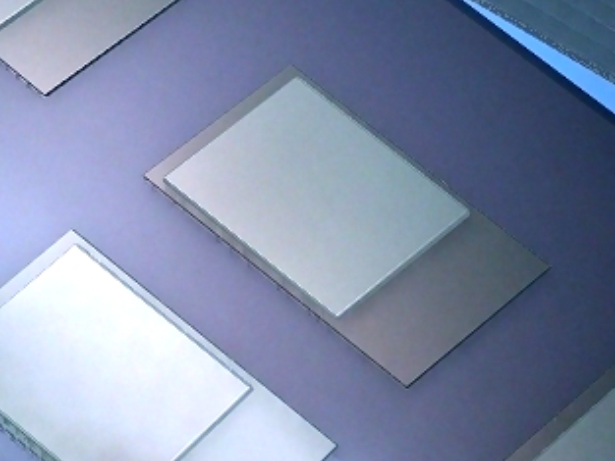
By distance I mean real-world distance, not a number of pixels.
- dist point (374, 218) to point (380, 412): 5.1 centimetres
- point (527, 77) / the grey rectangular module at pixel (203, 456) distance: 13.2 centimetres
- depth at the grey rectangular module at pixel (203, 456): 54.6 centimetres
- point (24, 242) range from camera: 58.2 centimetres
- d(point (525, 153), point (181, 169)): 8.3 centimetres
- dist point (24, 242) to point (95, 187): 2.3 centimetres
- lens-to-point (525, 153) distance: 59.4 centimetres
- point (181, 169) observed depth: 58.9 centimetres
